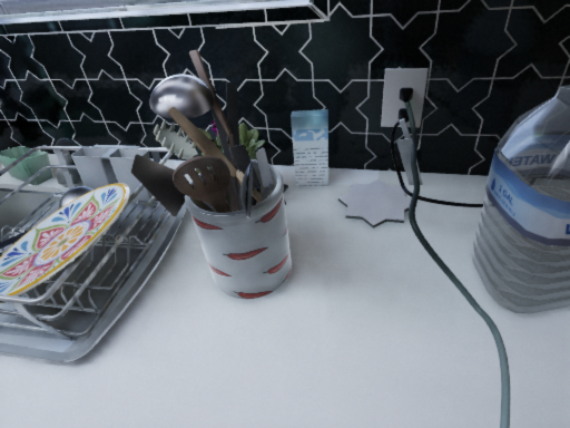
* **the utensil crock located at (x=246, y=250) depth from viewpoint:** 0.506 m
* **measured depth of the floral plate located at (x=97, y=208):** 0.634 m
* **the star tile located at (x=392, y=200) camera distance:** 0.720 m
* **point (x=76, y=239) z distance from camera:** 0.570 m
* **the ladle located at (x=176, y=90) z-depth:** 0.489 m
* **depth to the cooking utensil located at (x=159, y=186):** 0.499 m
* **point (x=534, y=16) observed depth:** 0.580 m
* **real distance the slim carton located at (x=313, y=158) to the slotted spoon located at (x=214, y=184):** 0.350 m
